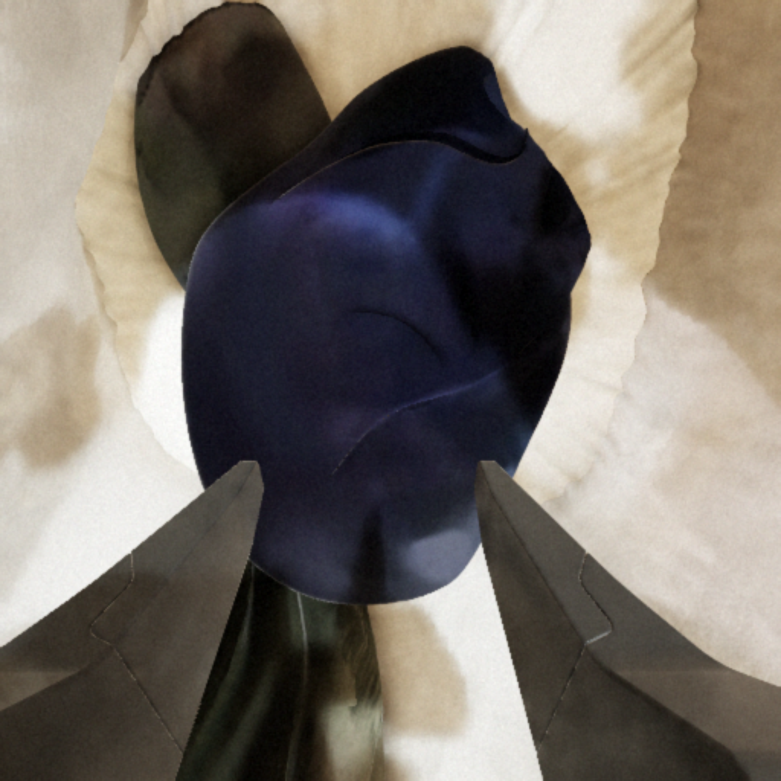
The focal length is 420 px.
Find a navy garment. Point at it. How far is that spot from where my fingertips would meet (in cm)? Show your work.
Where the fingertips would meet: pixel (368, 476), depth: about 10.9 cm
Navy garment: pixel (321, 287), depth: about 21.8 cm
Forward = object depth - fingertip depth = 21.8 - 10.9 = 10.9 cm
Right of the fingertips: about -3.1 cm
Down from the fingertips: about -7.6 cm
Total distance = sqrt(forward^2 + right^2 + down^2) = sqrt(10.9^2 + (-3.1)^2 + (-7.6)^2) = 13.6 cm
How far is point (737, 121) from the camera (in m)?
0.189
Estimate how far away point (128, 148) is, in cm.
29.4
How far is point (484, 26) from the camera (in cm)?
27.3
